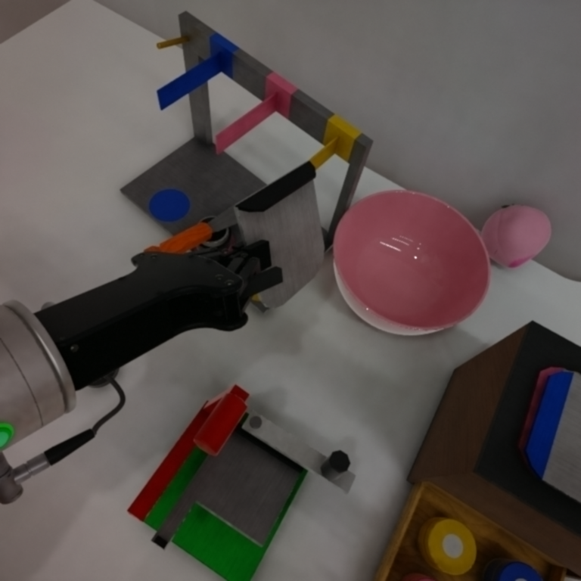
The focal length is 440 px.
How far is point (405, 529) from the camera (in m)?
0.353
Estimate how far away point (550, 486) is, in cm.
26.6
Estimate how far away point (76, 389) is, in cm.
19.7
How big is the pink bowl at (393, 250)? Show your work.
Physical size ≈ 14.8 cm
Opposite edges: (333, 262), (490, 262)
Size in the image = 490 − 333 = 157 px
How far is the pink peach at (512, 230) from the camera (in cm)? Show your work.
Physical size ≈ 6.2 cm
Opposite edges: (494, 213), (536, 254)
Size in the image = √((536 − 494)² + (254 − 213)²) = 59 px
Depth = focal length × physical size ÷ size in the image = 440 × 6.2 ÷ 59 = 46.2 cm
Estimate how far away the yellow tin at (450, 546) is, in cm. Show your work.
Physical size ≈ 4.4 cm
Opposite edges: (417, 546), (475, 546)
Size in the image = 475 − 417 = 58 px
Depth = focal length × physical size ÷ size in the image = 440 × 4.4 ÷ 58 = 33.4 cm
